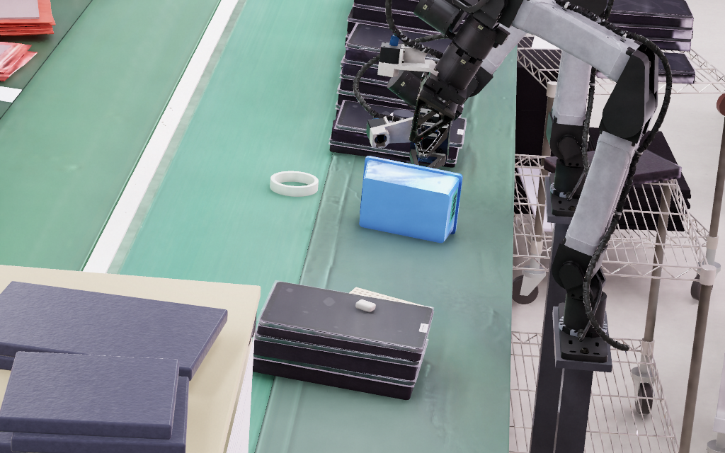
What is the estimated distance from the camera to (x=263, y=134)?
4.222 metres

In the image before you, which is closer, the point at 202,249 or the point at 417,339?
the point at 417,339

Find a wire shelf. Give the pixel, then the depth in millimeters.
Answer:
(688, 419), 4270 millimeters

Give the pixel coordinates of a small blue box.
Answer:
[413,211]

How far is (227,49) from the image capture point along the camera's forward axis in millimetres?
4737

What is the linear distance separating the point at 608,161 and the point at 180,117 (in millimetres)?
1248

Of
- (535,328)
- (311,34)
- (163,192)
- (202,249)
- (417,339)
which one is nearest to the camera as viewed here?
(417,339)

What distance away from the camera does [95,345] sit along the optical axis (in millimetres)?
2225

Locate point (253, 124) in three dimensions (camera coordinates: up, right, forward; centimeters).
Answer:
(19.7, -21.1, 426.9)

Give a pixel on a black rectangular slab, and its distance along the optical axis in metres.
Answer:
(396,317), 3.226 metres

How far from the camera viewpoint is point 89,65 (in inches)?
179.52

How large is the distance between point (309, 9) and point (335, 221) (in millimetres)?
1376

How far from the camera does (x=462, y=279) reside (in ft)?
11.898

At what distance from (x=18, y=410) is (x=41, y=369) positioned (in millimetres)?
94

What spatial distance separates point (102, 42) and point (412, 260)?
1.306 metres

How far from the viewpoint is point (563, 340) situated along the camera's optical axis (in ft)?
10.966

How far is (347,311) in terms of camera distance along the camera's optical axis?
322.4 centimetres

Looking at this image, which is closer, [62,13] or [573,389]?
[573,389]

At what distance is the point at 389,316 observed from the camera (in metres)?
3.228

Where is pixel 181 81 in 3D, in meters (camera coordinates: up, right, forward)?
(0.297, -0.369, 4.490)
